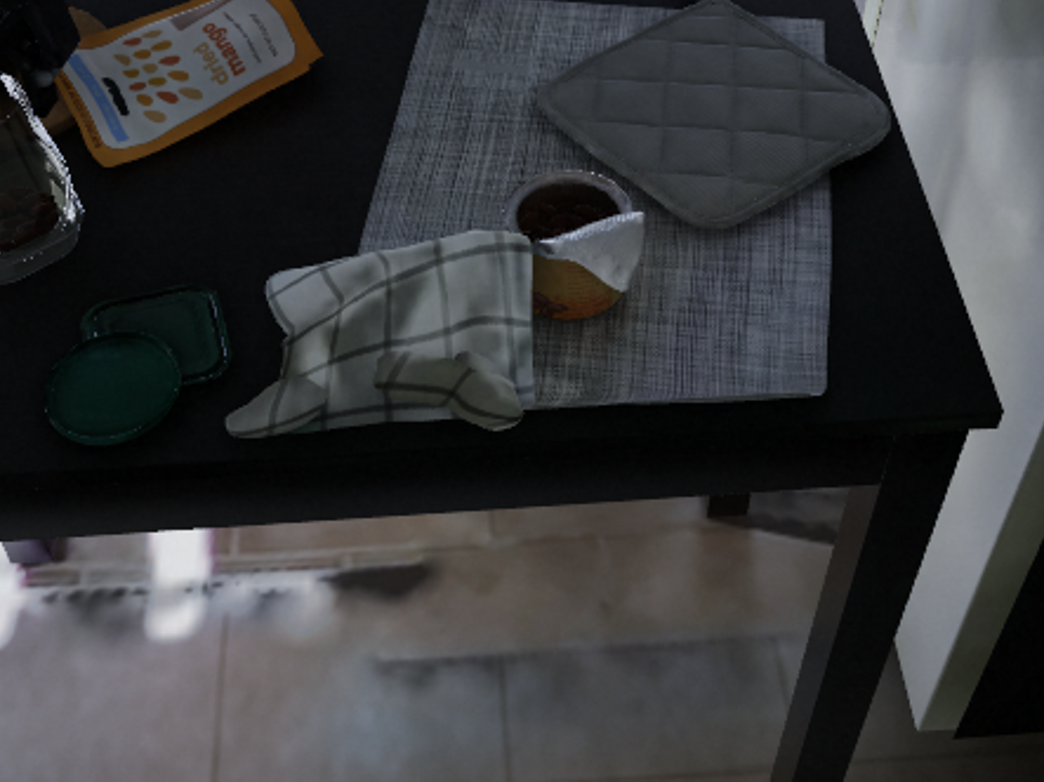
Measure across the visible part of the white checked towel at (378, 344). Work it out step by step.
True size: about 10.7 cm
Edges: (376, 252), (381, 421)
Size in pixels = sqrt((381 - 376)^2 + (421 - 252)^2) = 169 px
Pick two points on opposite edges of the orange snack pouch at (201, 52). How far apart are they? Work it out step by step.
True size: about 18.7 cm
Edges: (73, 117), (294, 7)
Size in pixels = sqrt((294 - 73)^2 + (117 - 7)^2) = 247 px
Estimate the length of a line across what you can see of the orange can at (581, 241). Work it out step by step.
True size: about 10.2 cm
Edges: (560, 169), (603, 312)
Size in pixels = sqrt((603 - 560)^2 + (312 - 169)^2) = 149 px
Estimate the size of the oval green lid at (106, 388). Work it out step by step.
True size: about 8.5 cm
Edges: (47, 409), (178, 365)
Size in pixels = sqrt((178 - 47)^2 + (409 - 365)^2) = 138 px
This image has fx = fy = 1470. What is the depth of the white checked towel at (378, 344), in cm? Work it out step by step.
Distance = focal length * true size / size in pixels = 1470 * 10.7 / 169 = 93.1 cm
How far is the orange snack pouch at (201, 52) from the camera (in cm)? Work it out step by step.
Distance = focal length * true size / size in pixels = 1470 * 18.7 / 247 = 111.3 cm
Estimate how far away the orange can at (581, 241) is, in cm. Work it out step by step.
Distance = focal length * true size / size in pixels = 1470 * 10.2 / 149 = 100.6 cm
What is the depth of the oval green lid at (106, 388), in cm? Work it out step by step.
Distance = focal length * true size / size in pixels = 1470 * 8.5 / 138 = 90.5 cm
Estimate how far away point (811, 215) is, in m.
1.062
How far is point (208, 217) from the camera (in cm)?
106.0
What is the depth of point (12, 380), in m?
0.958
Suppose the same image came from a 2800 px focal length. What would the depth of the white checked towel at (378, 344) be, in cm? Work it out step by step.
Distance = focal length * true size / size in pixels = 2800 * 10.7 / 169 = 177.3 cm
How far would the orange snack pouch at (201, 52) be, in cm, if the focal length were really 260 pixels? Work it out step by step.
Distance = focal length * true size / size in pixels = 260 * 18.7 / 247 = 19.7 cm
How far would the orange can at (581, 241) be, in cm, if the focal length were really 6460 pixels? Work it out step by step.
Distance = focal length * true size / size in pixels = 6460 * 10.2 / 149 = 442.2 cm
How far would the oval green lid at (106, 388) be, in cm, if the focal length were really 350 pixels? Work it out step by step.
Distance = focal length * true size / size in pixels = 350 * 8.5 / 138 = 21.6 cm
